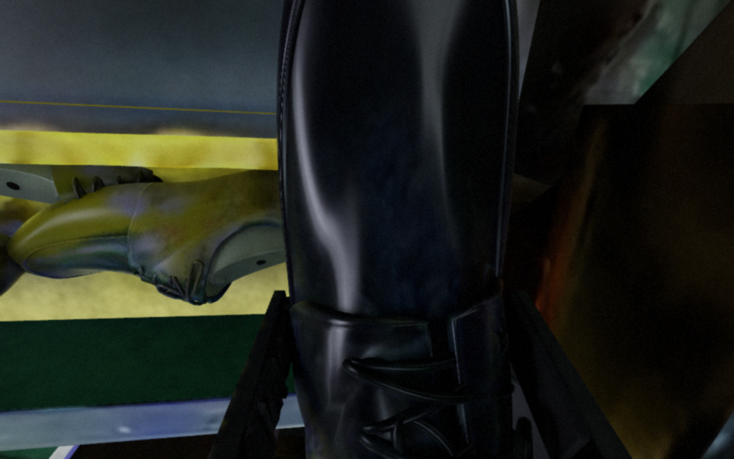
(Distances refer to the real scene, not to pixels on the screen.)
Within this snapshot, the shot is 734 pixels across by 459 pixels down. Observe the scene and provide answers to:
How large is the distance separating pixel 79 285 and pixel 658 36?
1.402 meters

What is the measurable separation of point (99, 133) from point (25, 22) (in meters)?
0.063

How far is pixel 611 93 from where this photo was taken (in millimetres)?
910

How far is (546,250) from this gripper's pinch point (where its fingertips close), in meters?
0.284

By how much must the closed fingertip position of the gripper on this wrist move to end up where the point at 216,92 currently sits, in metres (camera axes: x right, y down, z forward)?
(-0.108, -0.118, 0.076)

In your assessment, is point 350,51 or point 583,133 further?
point 583,133

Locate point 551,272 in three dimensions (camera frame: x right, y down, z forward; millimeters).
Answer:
(197, 46, 328)

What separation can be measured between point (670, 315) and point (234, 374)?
0.372m

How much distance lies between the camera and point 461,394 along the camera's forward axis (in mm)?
78

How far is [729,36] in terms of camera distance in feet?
0.627

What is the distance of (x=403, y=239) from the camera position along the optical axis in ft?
0.286

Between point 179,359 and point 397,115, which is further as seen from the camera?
point 179,359

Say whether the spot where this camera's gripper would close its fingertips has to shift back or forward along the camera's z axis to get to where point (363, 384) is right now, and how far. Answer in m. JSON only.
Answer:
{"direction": "back", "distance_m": 0.042}

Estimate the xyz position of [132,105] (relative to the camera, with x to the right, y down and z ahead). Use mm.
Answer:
(-147, -78, 192)

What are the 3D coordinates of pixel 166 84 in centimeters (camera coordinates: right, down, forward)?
(-12.4, -9.0, 19.0)

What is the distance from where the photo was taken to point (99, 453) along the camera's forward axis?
2.337ft

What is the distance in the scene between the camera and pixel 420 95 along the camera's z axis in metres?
0.087

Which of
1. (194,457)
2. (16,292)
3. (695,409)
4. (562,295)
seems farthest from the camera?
(194,457)

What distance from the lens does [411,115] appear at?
0.087m

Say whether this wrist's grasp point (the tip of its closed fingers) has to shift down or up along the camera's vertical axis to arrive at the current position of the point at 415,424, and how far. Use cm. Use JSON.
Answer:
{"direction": "down", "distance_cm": 1.7}

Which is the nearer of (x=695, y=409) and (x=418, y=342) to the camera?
(x=418, y=342)

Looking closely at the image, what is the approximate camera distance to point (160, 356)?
0.332 m

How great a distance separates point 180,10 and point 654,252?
35.1 centimetres

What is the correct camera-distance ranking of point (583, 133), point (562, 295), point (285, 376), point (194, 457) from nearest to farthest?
point (285, 376) < point (583, 133) < point (562, 295) < point (194, 457)

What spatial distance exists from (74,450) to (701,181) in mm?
1182

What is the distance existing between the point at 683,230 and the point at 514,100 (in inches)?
7.56

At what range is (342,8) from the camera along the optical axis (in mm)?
81
